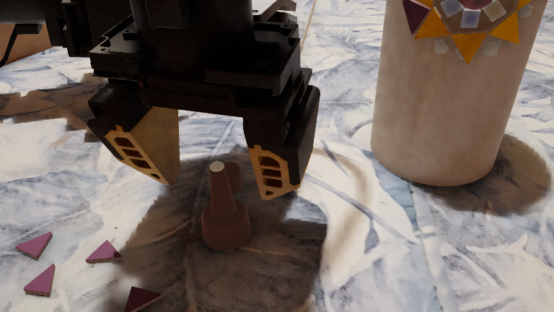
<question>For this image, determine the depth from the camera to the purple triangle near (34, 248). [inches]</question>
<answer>Maybe 11.4 inches.</answer>
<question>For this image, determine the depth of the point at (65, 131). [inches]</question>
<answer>Maybe 15.9 inches.</answer>
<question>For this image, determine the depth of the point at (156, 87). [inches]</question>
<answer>Maybe 8.4 inches.</answer>
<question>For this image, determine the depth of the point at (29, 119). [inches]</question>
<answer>Maybe 16.6 inches.</answer>
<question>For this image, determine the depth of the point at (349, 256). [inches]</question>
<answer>Maybe 11.1 inches.</answer>
